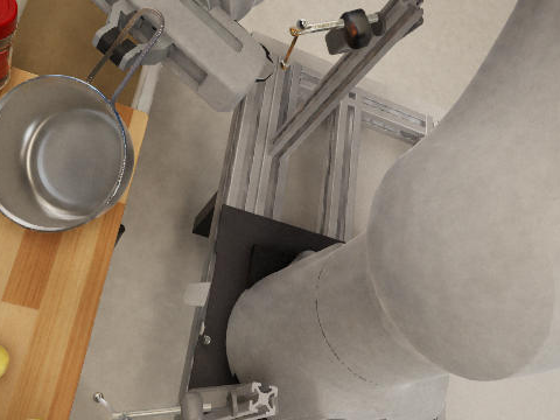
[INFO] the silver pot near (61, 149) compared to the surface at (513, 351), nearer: the surface at (513, 351)
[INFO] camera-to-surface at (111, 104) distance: 488mm
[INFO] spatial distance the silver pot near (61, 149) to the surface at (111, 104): 88mm
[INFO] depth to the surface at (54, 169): 546mm
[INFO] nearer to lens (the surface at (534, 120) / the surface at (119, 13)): the surface at (534, 120)
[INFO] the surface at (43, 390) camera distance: 490mm
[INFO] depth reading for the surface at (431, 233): 219mm
